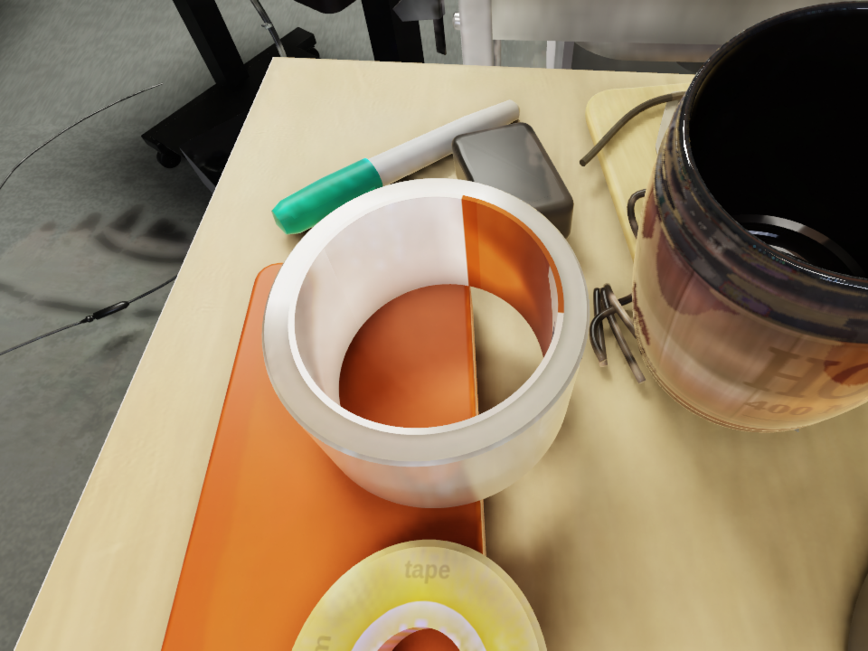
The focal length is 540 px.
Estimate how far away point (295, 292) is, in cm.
15.4
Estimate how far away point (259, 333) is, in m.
0.204
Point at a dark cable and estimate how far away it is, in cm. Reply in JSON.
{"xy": [659, 101], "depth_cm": 29.0}
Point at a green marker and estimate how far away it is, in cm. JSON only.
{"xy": [410, 163], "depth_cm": 27.1}
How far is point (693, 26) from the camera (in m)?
0.380
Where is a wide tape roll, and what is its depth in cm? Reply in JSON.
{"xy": [485, 253], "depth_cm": 19.2}
